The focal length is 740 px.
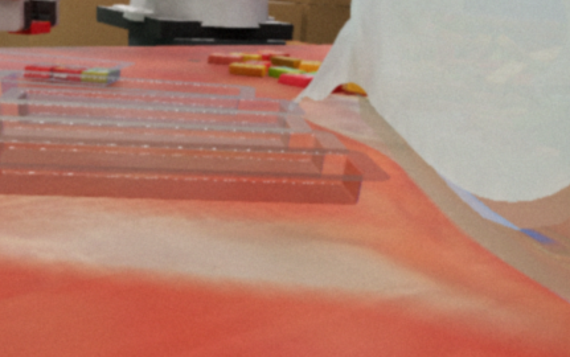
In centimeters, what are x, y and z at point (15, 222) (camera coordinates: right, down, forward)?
(-7.6, 1.3, 20.9)

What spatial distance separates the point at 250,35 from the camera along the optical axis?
858mm

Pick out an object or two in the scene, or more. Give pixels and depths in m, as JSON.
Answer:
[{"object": "tray", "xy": [90, 110], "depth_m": 0.322}]

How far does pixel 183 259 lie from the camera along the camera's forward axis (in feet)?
0.63

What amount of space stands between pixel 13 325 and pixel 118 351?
24 millimetres

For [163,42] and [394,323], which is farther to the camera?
[163,42]

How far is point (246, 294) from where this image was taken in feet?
0.57

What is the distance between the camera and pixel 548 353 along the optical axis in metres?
0.16

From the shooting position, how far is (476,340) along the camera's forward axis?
16.0cm

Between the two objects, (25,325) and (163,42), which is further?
(163,42)

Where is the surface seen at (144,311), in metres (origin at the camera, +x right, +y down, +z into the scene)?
(-0.031, 0.029, 0.162)

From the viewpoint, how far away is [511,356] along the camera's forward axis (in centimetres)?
15.5

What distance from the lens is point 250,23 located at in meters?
0.85

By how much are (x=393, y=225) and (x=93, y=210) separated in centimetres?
9.2

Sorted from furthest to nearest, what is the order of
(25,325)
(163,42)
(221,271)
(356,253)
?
(163,42) > (356,253) > (221,271) > (25,325)

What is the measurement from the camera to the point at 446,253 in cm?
21.2

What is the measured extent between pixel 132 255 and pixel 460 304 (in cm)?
8.3

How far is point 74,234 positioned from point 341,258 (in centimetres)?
7.4
